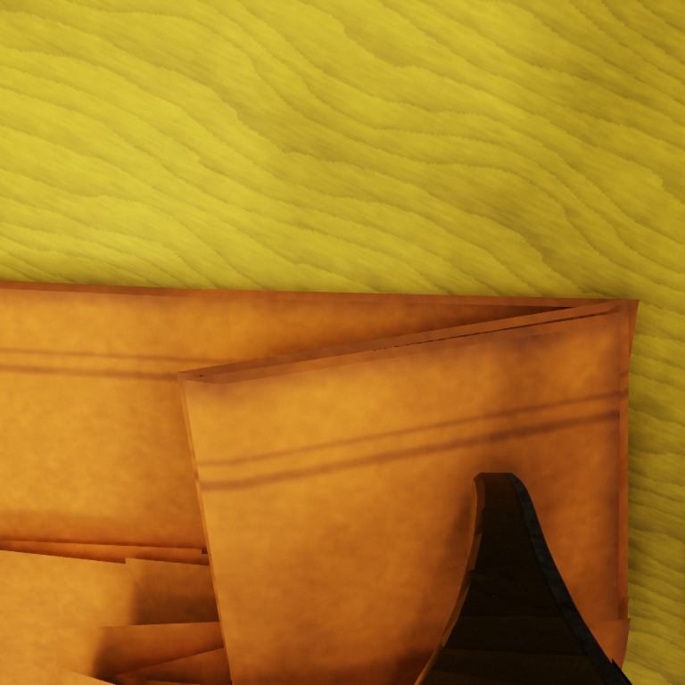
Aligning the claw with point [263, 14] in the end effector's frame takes 60 millimeters to the left and 80 millimeters up.
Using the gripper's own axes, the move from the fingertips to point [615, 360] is 4 millimeters to the right, 20 millimeters up and 21 millimeters forward.
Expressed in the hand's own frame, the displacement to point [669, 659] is 32 millimeters to the right, 61 millimeters down and 33 millimeters forward.
